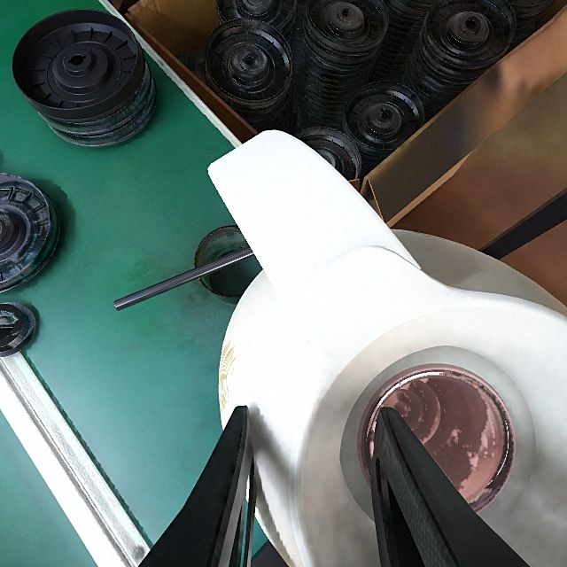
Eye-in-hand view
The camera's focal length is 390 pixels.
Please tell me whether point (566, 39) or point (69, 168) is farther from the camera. Farther: point (566, 39)
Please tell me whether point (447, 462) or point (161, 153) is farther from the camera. Farther: point (161, 153)
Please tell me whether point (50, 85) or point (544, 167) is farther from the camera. Farther: point (544, 167)
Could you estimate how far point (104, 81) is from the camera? 42.9 centimetres from the camera.
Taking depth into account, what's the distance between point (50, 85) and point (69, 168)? Around 8.9 centimetres.
